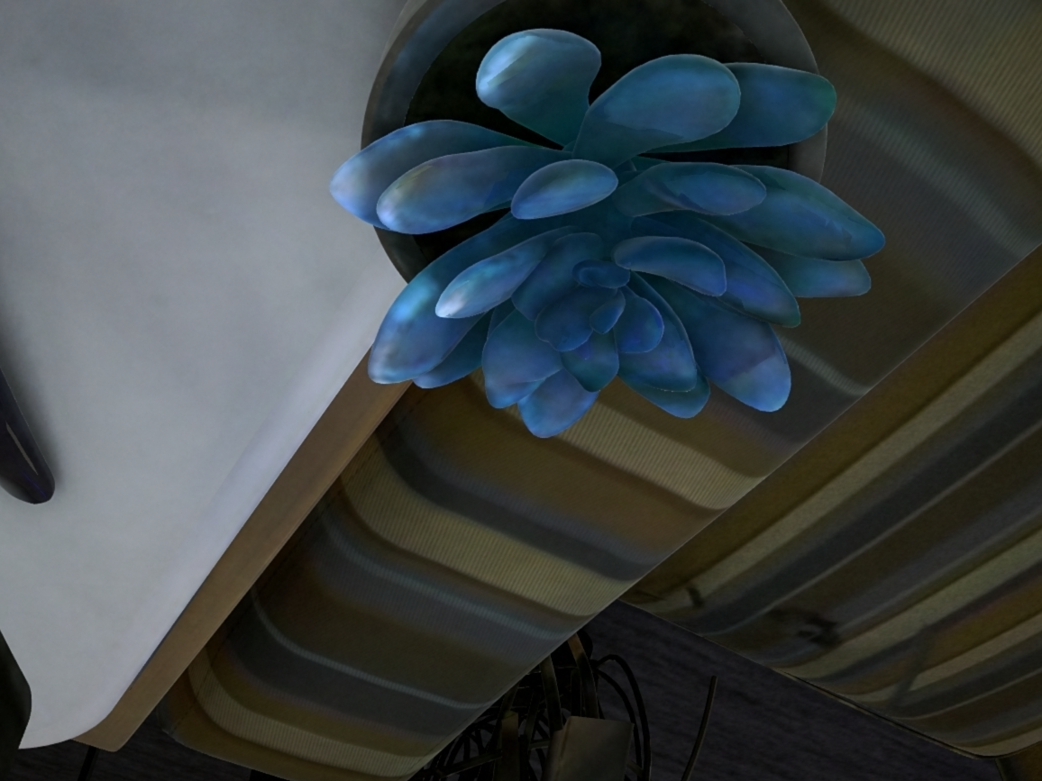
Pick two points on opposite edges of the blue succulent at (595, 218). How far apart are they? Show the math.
Real span ≈ 5.8 cm
Endpoints: (359, 218), (866, 218)
Span in the image = 866 - 359 = 507 px
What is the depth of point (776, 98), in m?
0.10
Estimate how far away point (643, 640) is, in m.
1.38
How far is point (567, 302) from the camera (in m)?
0.12
